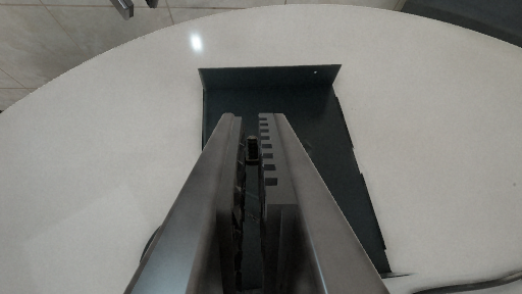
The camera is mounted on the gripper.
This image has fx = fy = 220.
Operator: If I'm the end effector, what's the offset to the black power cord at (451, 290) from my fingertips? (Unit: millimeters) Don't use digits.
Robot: one hundred seventy-four millimetres to the right, one hundred seventy-one millimetres down, fifty millimetres forward
